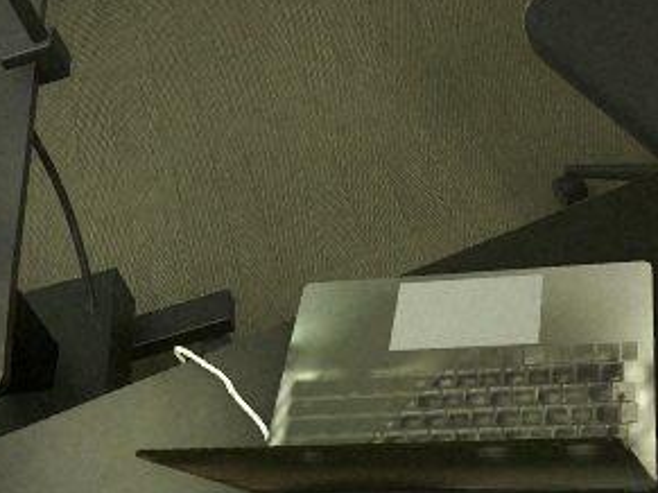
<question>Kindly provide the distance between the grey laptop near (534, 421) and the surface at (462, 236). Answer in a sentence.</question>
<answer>They're about 120.6 cm apart.</answer>
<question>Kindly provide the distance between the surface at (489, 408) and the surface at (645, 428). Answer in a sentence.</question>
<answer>They're about 12.0 cm apart.</answer>
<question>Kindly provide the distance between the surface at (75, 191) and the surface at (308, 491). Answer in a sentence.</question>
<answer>They're about 169.0 cm apart.</answer>
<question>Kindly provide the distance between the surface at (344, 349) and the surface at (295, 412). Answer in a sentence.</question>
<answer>They're about 7.0 cm apart.</answer>
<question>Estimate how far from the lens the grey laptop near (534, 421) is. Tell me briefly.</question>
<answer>Maybe 94.6 cm.</answer>
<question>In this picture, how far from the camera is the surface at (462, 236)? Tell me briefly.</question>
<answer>Approximately 214.1 cm.</answer>
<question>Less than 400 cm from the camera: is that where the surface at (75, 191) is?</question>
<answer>Yes.</answer>
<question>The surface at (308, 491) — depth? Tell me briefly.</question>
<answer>Maybe 95.6 cm.</answer>
